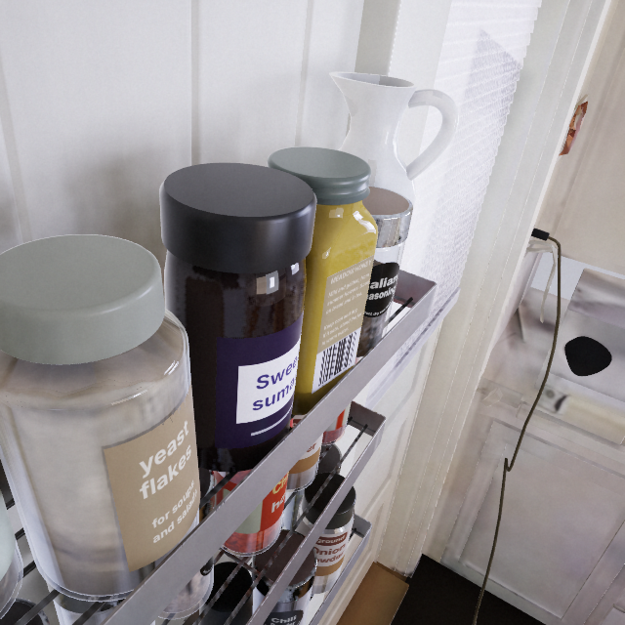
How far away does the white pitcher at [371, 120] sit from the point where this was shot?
11 inches.
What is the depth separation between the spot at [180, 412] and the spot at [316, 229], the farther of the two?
2 inches.
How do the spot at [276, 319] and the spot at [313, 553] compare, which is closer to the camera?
The spot at [276, 319].
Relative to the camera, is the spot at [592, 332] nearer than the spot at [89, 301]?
No.
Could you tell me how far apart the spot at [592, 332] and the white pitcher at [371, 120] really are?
51 inches.
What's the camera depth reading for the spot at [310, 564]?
15 inches.
